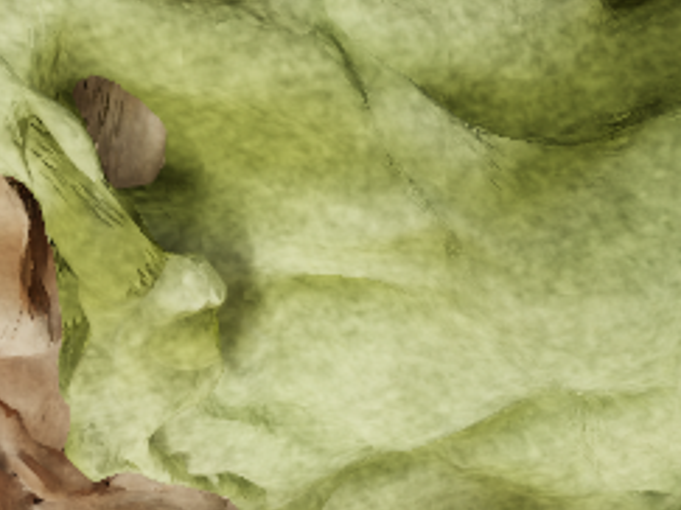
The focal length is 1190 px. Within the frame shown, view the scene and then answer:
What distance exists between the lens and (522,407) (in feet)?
0.71

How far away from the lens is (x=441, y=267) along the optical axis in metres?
0.19

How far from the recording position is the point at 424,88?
0.18m

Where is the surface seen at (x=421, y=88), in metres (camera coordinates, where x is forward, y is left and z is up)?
(0.181, -0.012, 0.025)

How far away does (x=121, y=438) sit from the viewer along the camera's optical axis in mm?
198

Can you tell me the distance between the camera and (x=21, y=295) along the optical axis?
20.3 centimetres

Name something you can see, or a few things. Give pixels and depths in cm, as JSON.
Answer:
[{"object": "yellow-green towel", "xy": [402, 133], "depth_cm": 18.1}]

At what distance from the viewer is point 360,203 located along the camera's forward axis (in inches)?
7.30

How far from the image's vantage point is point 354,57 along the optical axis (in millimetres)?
182

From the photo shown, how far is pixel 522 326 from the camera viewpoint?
18.7cm

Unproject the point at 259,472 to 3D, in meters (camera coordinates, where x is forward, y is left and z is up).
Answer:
(0.221, 0.014, -0.040)

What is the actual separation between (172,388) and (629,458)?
0.267ft
